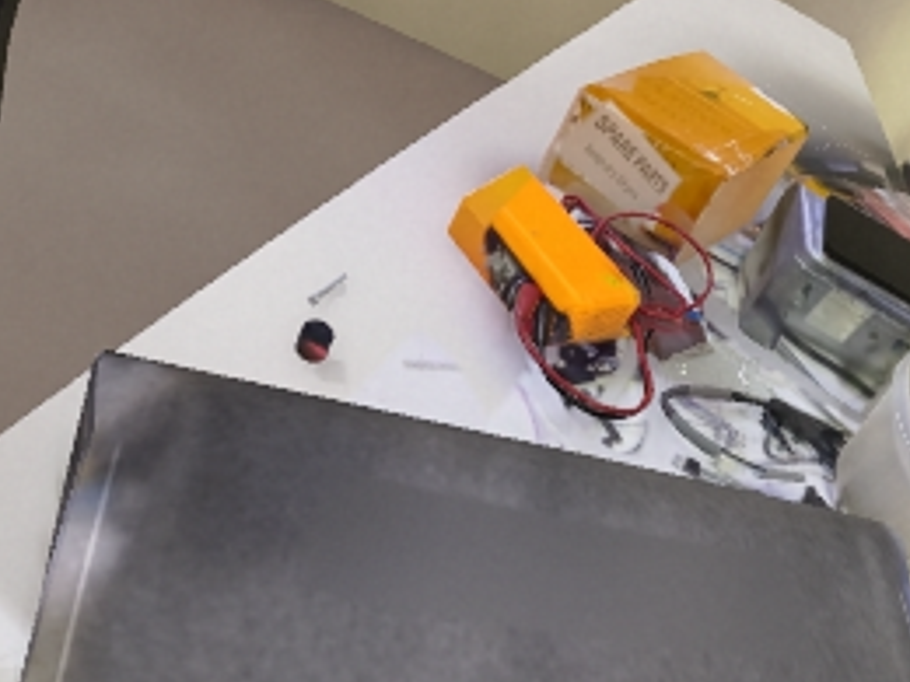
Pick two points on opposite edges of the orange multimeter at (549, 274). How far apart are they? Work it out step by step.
Real size ≈ 12.2 cm
Endpoints: (474, 189), (603, 335)
Apparent size = √((603 − 474)² + (335 − 189)²) = 195 px
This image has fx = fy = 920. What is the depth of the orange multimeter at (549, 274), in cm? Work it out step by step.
Depth = focal length × real size / apparent size = 920 × 12.2 / 195 = 57.6 cm
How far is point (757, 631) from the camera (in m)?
0.31
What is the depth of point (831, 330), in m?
0.60
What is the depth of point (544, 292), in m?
0.53
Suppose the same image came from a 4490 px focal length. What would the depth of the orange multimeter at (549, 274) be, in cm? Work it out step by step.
Depth = focal length × real size / apparent size = 4490 × 12.2 / 195 = 280.9 cm
